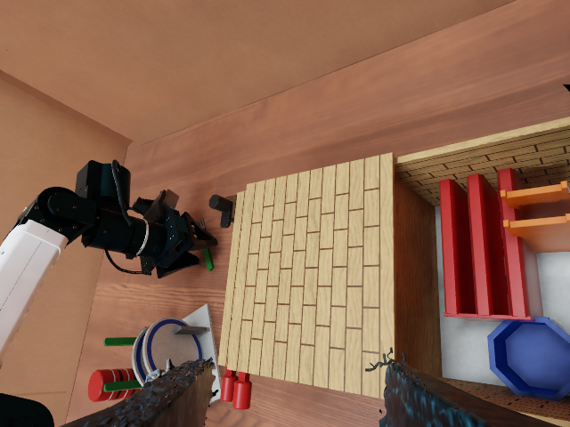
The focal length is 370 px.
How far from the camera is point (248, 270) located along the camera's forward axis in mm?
370

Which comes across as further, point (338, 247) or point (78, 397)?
point (78, 397)

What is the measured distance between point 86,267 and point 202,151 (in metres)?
0.432

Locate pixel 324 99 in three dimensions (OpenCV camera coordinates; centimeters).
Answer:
(6.2, -17.9, 58.2)

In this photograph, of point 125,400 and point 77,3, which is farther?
point 77,3

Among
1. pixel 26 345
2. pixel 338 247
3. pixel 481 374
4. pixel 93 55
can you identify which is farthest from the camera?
pixel 26 345

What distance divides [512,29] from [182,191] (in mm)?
617

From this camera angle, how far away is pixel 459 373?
35.7cm

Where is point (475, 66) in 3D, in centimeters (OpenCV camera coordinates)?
(22.3, -17.3, 43.6)

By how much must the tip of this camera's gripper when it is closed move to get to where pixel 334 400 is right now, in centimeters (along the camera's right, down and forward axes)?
(5.6, 17.8, 34.7)

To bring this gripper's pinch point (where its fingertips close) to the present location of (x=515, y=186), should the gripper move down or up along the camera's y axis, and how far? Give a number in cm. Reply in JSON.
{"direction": "up", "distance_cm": 6.6}

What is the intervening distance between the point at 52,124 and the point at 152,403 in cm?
101.0

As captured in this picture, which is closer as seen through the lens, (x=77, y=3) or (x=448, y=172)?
(x=448, y=172)

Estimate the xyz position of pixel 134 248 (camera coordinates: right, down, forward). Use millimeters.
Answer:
(-221, 52, 548)

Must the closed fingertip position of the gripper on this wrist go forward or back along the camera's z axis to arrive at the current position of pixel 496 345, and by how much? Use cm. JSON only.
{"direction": "forward", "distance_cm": 21.5}

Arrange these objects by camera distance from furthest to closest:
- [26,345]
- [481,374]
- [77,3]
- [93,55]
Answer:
[26,345]
[93,55]
[77,3]
[481,374]

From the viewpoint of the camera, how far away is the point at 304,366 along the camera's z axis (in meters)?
0.304

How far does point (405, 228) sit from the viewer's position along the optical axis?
343 millimetres

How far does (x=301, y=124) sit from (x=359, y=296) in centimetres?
37.5

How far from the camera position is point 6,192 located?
80.2 cm

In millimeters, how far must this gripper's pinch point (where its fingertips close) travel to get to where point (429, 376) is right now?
34

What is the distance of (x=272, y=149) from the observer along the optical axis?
63.2cm

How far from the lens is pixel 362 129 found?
0.519 metres

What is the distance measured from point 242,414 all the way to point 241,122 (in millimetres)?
493

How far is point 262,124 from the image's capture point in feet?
2.185

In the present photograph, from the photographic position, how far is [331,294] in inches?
12.06

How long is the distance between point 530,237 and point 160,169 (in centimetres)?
76.1
